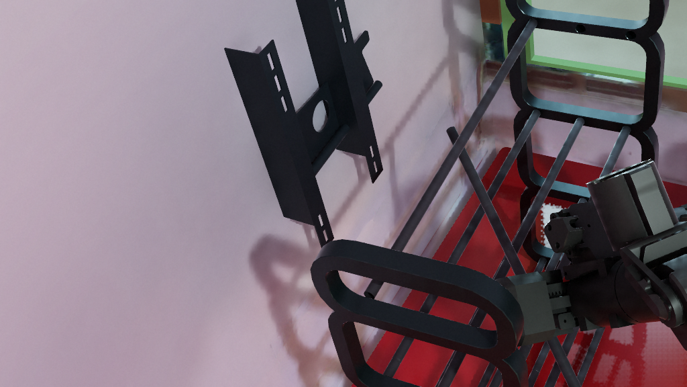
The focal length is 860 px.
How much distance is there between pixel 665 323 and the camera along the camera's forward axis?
647 mm

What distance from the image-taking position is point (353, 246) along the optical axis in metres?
0.724

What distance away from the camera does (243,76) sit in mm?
902

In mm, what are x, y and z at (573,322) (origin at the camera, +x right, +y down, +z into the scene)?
(210, 118, 786)

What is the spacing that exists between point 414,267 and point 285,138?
0.299m

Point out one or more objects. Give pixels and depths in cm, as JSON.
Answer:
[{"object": "black metal rack", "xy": [381, 317], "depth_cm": 76.7}, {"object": "dark grey metal rod", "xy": [465, 165], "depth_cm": 95.8}]

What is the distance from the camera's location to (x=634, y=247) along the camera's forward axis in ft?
2.211

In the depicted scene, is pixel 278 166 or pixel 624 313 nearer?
pixel 624 313

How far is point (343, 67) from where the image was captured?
1.011 m

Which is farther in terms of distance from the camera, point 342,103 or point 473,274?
point 342,103

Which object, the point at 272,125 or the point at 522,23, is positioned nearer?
the point at 272,125

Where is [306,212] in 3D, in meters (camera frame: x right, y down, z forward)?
(-0.044, 0.023, 1.022)

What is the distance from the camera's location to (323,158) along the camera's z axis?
1047 mm

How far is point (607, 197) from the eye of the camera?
69.8 centimetres

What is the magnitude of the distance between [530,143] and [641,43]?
24.8cm

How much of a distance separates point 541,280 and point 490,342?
8.4 cm

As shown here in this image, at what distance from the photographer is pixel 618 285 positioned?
0.722 m

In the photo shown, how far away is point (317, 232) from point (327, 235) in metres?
0.027
